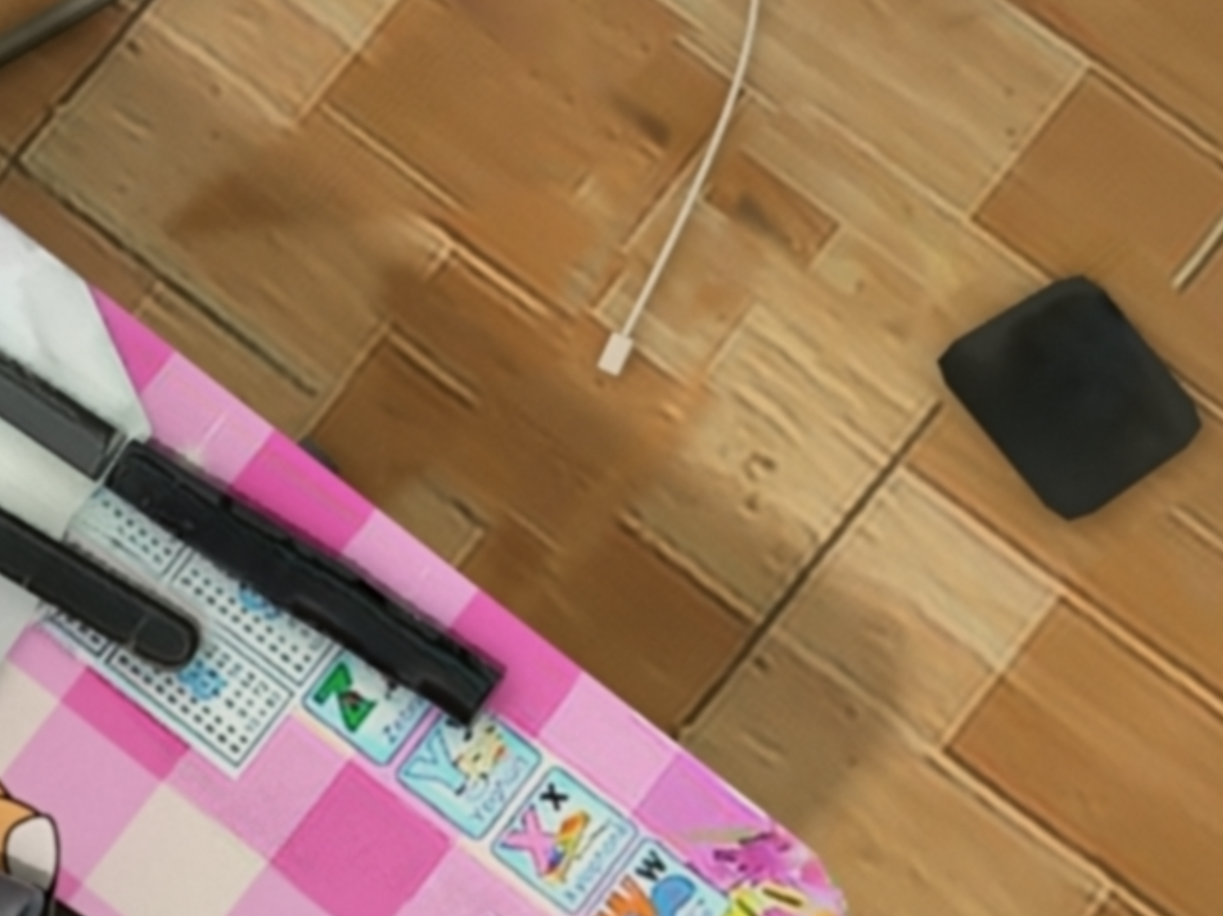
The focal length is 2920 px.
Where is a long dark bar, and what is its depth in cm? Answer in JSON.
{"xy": [141, 468], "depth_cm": 91.2}
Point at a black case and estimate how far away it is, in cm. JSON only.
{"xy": [1051, 415], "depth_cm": 122.8}
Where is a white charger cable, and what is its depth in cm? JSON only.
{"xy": [620, 345], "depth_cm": 125.3}
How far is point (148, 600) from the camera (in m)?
0.912
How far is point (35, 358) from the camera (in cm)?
93.1
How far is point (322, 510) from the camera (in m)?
0.919
